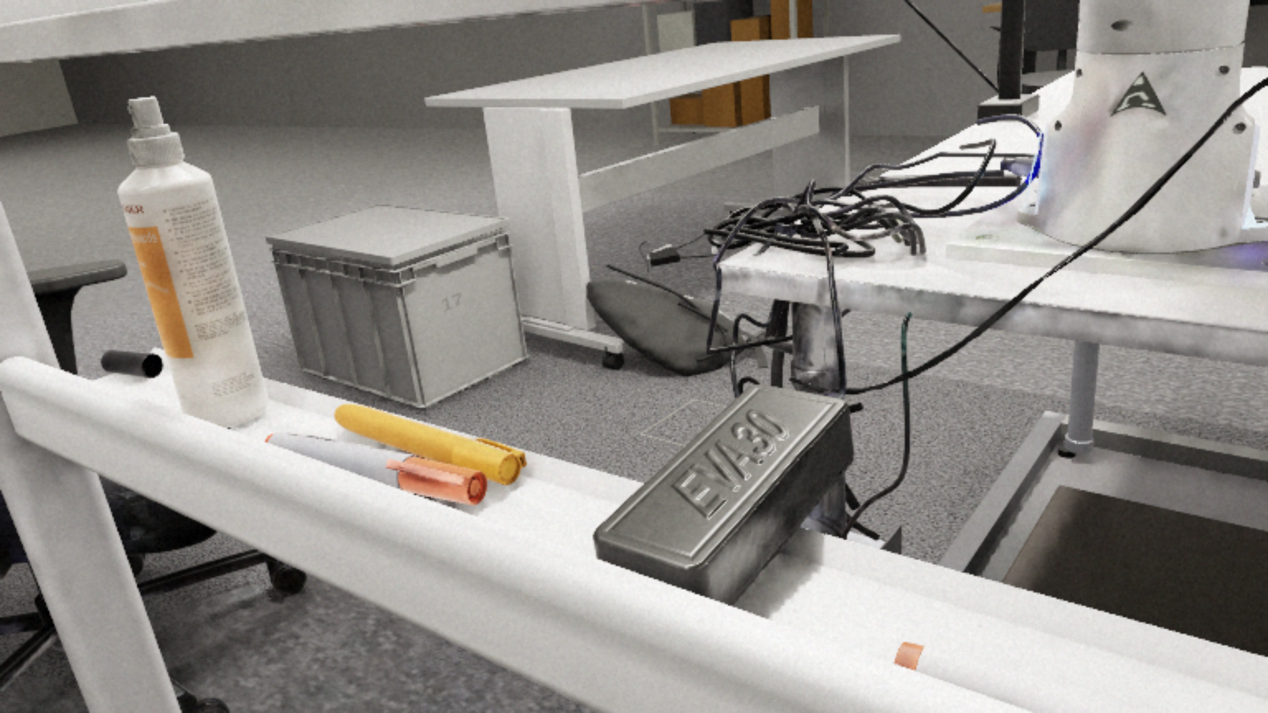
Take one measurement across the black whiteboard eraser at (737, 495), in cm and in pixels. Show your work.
Real size ~ 5.7 cm
Edge pixels: (687, 445), (785, 544)
Size in pixels = sqrt((785 - 687)**2 + (544 - 445)**2) = 139 px
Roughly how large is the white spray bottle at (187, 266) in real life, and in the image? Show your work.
Real size ~ 15.1 cm
Edge pixels: (159, 165), (233, 425)
Size in pixels = sqrt((233 - 159)**2 + (425 - 165)**2) = 270 px
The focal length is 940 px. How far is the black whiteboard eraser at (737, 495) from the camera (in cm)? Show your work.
Depth = focal length * real size / size in pixels = 940 * 5.7 / 139 = 38.5 cm
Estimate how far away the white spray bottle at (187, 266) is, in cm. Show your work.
Depth = focal length * real size / size in pixels = 940 * 15.1 / 270 = 52.6 cm
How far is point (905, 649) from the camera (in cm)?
29.4
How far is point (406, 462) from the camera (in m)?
0.450
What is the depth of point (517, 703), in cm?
141.9
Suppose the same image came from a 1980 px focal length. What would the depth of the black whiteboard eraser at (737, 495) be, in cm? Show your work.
Depth = focal length * real size / size in pixels = 1980 * 5.7 / 139 = 81.2 cm
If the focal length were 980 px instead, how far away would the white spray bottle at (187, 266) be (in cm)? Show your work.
Depth = focal length * real size / size in pixels = 980 * 15.1 / 270 = 54.8 cm
